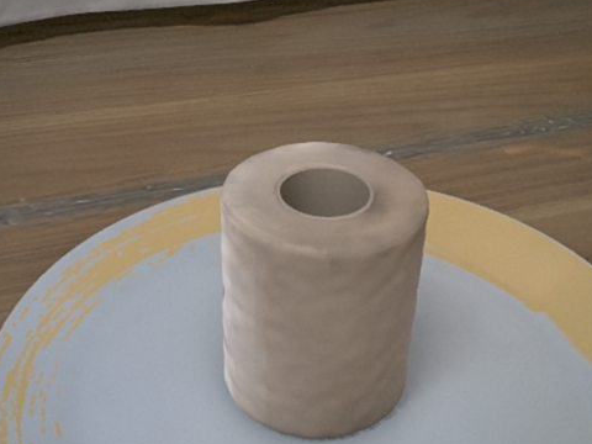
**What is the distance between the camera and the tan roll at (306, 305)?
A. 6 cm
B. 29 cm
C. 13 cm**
B

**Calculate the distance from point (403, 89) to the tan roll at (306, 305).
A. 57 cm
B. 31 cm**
B

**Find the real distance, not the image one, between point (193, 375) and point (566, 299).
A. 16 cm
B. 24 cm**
A

